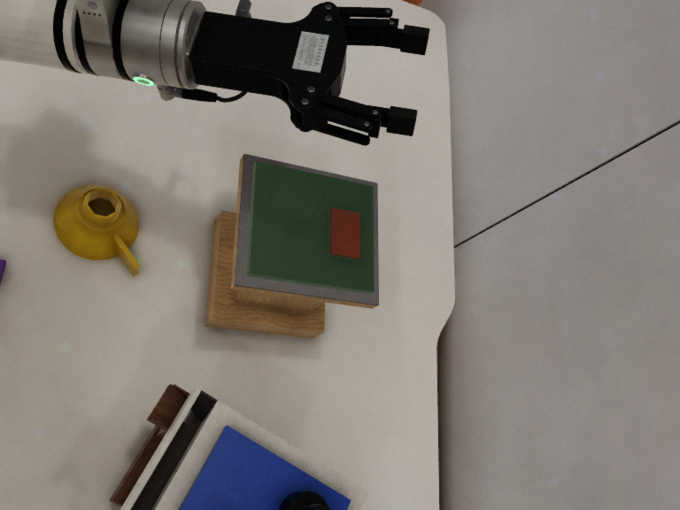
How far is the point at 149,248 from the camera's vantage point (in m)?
0.619

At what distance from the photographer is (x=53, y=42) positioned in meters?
0.423

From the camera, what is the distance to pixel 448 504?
69.6 cm

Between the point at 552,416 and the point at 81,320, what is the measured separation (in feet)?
1.366

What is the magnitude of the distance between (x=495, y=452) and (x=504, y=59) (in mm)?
425

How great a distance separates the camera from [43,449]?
531 millimetres

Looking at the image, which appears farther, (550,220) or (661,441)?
(550,220)

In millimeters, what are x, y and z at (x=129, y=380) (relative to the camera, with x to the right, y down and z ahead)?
(-181, 108, 575)

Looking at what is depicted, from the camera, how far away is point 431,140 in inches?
31.87

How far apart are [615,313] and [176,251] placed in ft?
1.284

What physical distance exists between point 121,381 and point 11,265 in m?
0.135

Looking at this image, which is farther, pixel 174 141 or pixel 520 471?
pixel 174 141

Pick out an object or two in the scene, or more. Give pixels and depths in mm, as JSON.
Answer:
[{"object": "green square panel", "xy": [312, 245], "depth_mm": 523}, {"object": "square-topped stand", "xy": [243, 296], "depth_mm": 588}, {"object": "funnel", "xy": [97, 231], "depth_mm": 575}]

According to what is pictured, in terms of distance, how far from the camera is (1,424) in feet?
1.721

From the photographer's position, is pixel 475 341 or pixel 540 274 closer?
pixel 540 274

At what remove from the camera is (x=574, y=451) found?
55.3 centimetres

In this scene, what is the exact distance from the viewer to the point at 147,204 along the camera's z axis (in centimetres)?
63.2

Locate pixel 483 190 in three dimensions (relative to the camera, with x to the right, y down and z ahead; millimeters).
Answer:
(161, -72, 749)
